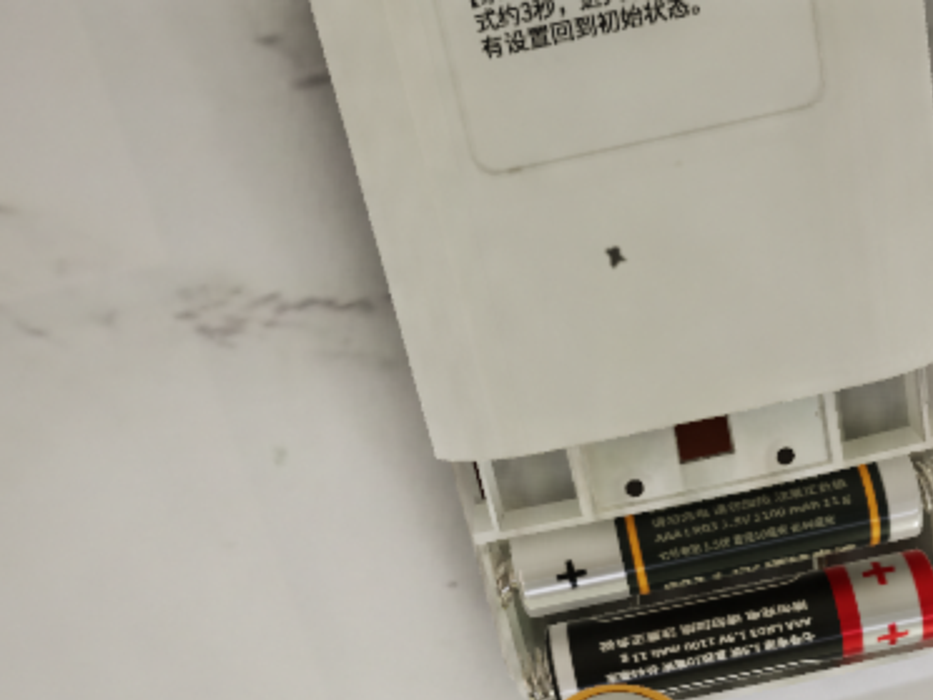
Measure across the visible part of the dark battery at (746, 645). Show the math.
Real span ≈ 1.0 cm
Endpoints: (734, 587), (753, 677)
Apparent span = sqrt((753 - 734)^2 + (677 - 587)^2) = 92 px
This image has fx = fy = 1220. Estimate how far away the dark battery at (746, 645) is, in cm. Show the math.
Depth = focal length * real span / apparent span = 1220 * 1.0 / 92 = 13.3 cm
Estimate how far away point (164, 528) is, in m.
0.139
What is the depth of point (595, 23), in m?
0.105
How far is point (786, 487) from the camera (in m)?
0.128
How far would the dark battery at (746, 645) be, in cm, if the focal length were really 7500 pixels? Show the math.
Depth = focal length * real span / apparent span = 7500 * 1.0 / 92 = 81.5 cm
